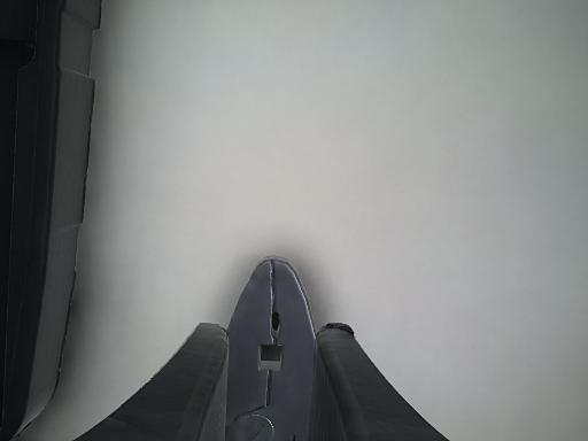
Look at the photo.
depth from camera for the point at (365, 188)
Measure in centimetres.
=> About 18.5 centimetres.
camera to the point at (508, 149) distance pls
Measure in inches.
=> About 7.3 inches.
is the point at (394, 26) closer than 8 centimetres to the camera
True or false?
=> False.
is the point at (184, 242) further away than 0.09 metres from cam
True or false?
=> True.
